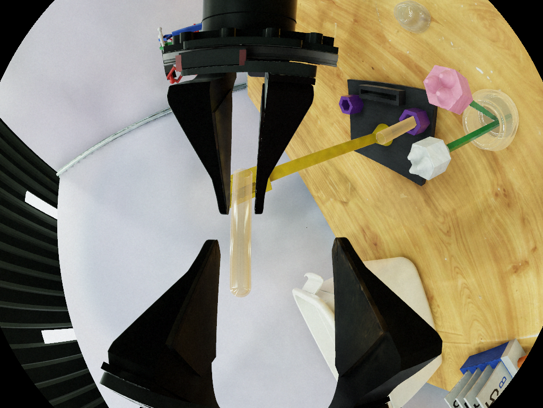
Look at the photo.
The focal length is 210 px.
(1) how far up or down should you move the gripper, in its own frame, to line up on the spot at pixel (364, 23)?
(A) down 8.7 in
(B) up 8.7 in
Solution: (B)
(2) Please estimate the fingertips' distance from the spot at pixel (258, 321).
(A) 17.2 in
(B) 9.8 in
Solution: (A)
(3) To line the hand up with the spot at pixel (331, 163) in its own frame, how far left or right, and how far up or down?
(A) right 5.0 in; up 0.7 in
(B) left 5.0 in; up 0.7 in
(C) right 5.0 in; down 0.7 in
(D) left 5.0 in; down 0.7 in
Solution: (C)
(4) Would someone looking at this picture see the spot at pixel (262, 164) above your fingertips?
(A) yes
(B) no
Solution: (A)
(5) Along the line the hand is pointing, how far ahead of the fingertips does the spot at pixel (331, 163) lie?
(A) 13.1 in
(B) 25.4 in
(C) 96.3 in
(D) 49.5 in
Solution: (A)
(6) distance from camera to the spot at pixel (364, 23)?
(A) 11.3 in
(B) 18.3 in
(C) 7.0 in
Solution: (C)
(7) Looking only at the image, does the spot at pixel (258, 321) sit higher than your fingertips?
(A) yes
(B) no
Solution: (B)
